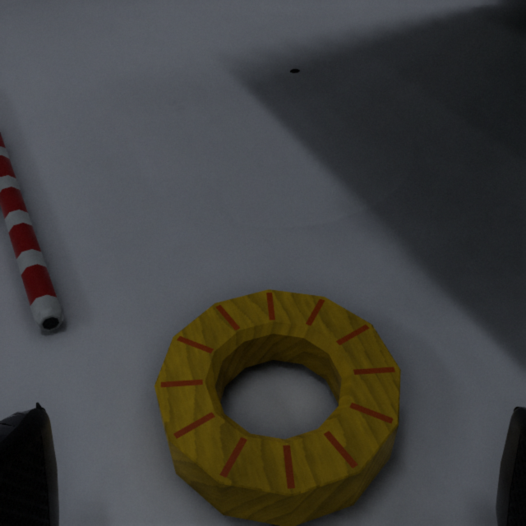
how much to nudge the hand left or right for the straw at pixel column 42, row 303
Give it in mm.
60mm to the left
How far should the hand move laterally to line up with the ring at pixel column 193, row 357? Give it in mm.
18mm to the left
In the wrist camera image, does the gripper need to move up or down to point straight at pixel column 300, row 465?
down
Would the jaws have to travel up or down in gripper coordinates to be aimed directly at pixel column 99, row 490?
down
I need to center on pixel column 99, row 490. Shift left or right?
left
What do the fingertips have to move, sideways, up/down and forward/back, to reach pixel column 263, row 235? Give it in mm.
2mm to the left, 11mm up, 97mm forward
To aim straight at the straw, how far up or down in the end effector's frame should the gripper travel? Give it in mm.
2mm up
